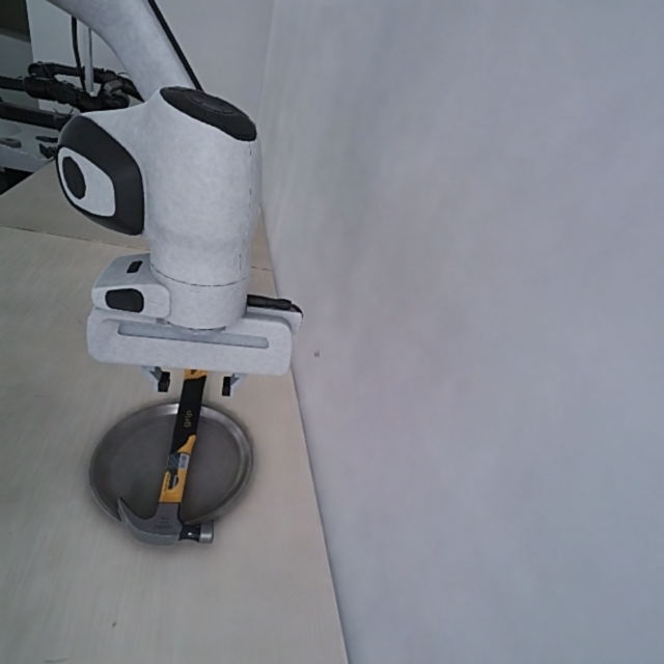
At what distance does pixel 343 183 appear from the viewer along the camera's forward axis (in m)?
0.561

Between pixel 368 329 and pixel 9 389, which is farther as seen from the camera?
pixel 9 389

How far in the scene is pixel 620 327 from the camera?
173 mm

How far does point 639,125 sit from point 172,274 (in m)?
0.309

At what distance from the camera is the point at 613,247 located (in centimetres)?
18.0

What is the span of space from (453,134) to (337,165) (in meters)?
0.318

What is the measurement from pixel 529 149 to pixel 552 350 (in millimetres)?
125

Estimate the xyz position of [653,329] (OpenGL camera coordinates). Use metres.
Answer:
(0.136, 0.001, -0.161)

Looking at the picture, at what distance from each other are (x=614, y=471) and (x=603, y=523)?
2.5 centimetres

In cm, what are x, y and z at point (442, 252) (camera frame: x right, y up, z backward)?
(9.0, 6.5, -30.9)

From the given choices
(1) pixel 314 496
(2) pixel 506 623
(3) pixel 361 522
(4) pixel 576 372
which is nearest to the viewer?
(4) pixel 576 372

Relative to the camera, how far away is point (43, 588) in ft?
1.227

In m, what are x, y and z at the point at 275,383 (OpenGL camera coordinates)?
(-0.105, -0.095, -0.704)

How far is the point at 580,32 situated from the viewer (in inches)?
8.19

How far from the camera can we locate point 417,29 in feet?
1.276

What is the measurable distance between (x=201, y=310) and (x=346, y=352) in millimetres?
209

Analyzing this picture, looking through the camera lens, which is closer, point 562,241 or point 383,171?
point 562,241

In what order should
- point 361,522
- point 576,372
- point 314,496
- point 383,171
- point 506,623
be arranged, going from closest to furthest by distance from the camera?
point 576,372 → point 506,623 → point 361,522 → point 383,171 → point 314,496

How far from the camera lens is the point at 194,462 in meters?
0.528

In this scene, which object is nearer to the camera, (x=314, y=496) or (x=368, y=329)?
(x=368, y=329)

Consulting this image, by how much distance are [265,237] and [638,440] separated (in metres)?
1.203

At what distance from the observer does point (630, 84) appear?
0.180m

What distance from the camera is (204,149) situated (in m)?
0.261
